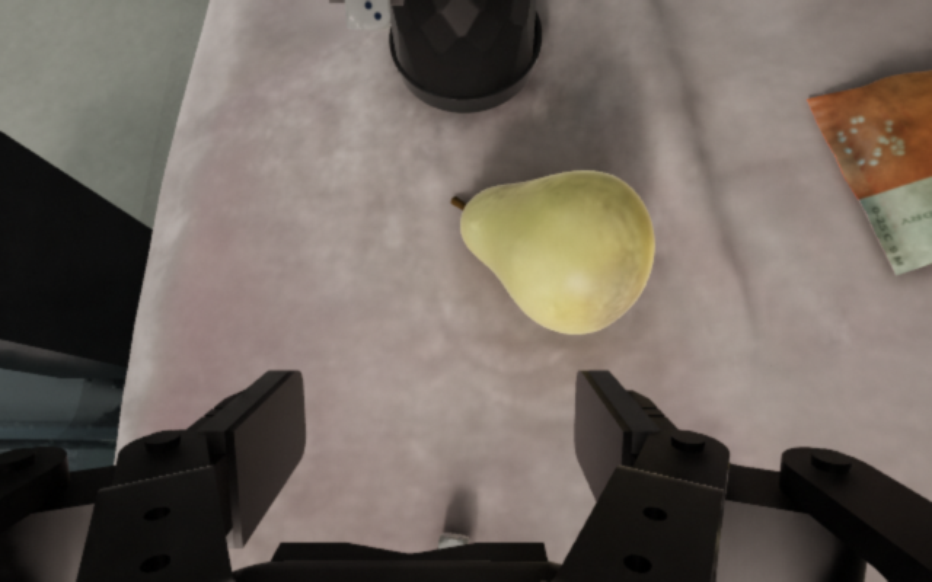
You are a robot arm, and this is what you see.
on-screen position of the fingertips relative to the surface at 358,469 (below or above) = above
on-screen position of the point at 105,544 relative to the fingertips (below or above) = below
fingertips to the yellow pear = 0.098 meters
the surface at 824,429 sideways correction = 0.166 meters to the right
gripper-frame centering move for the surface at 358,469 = 0.042 meters to the left and 0.070 meters down
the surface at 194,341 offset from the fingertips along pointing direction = 0.128 meters
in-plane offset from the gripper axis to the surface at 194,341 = 0.125 meters to the left and 0.017 meters down
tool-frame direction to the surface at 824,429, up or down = down
